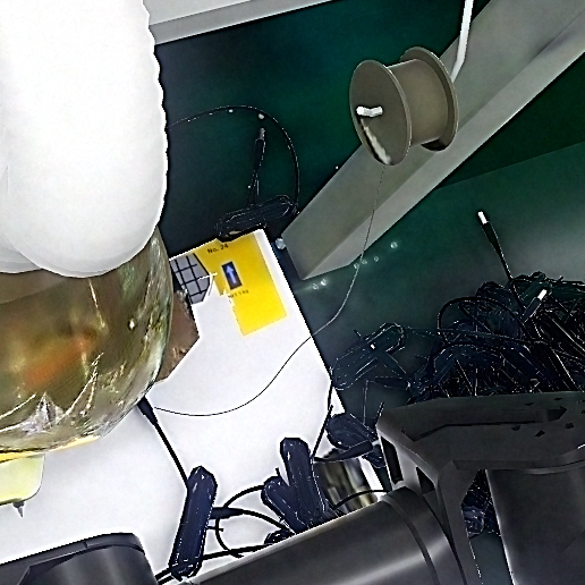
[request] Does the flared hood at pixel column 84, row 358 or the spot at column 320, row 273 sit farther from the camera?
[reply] The spot at column 320, row 273.
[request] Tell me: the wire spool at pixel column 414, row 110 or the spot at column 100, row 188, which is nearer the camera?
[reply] The spot at column 100, row 188.
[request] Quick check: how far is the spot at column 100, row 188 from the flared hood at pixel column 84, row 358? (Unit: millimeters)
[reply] 217 mm.
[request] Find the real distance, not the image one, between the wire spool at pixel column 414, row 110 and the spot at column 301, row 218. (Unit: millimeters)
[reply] 379 mm.
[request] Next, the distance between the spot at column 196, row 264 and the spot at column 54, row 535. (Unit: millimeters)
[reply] 240 mm.
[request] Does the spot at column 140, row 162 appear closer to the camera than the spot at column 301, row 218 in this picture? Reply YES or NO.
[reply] YES.
